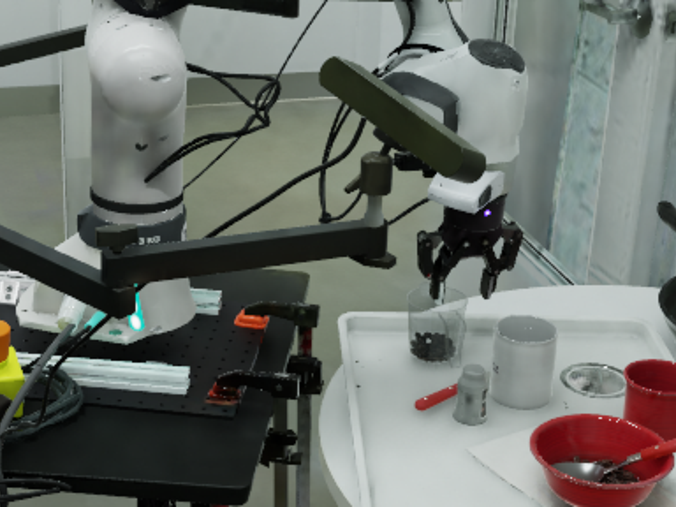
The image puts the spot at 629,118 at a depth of 2.91 meters.
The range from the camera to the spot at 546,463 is 1.72 meters.
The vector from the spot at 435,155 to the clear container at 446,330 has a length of 0.81 meters.
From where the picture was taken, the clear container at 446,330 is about 1.99 meters away.
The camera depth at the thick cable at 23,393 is 1.71 meters.
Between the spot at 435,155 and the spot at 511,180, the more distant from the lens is the spot at 511,180.
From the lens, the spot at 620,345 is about 2.14 meters away.
